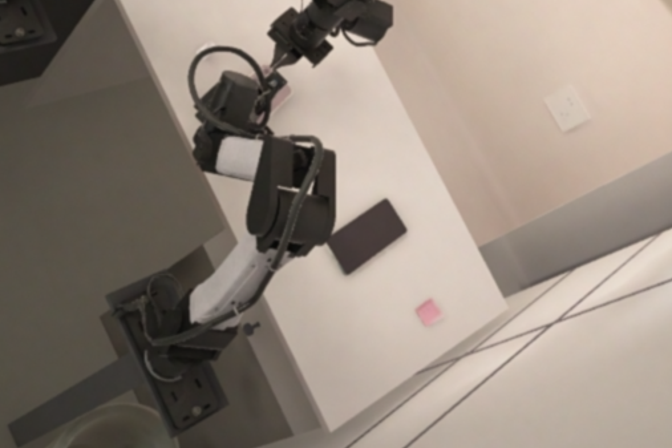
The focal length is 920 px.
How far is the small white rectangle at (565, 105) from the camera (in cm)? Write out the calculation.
Actual size ≈ 8.7 cm
Opposite edges: (556, 90), (576, 124)
Size in the image = √((576 - 556)² + (124 - 90)²) = 39 px
Distance = focal length · actual size / size in the image = 920 · 8.7 / 39 = 205.2 cm
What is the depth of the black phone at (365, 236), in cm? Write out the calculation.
Actual size ≈ 7.4 cm
Opposite edges: (353, 219), (377, 253)
Size in the image = √((377 - 353)² + (253 - 219)²) = 42 px
Distance = focal length · actual size / size in the image = 920 · 7.4 / 42 = 162.1 cm
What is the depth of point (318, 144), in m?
1.099
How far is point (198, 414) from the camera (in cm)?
131.9
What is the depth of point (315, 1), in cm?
145.4
